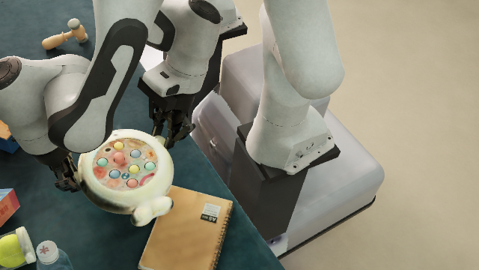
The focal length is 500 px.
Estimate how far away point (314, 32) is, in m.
0.880
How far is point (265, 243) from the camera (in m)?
1.102
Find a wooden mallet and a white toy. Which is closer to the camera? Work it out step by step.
Wooden mallet: at (58, 40), depth ≈ 139.0 cm
White toy: at (126, 155), depth ≈ 108.9 cm
Comparison: 108.9 < 139.0
Closer to the camera: white toy
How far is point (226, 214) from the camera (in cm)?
112.7
